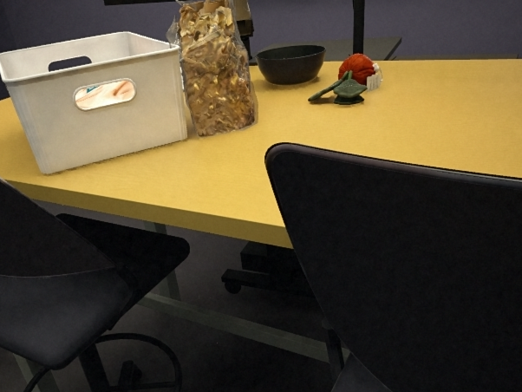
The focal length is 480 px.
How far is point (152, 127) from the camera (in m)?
0.842
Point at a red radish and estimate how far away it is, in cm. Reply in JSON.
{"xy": [354, 70], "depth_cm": 102.2}
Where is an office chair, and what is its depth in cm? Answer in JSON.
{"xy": [76, 290], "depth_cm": 101.8}
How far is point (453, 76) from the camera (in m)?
1.054
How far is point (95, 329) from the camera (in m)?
0.935
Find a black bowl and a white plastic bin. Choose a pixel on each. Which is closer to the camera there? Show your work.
Black bowl: at (276, 64), depth ~ 110.8 cm
White plastic bin: at (147, 125), depth ~ 83.6 cm
Compare the depths: 83.6 < 110.8
Closer: white plastic bin
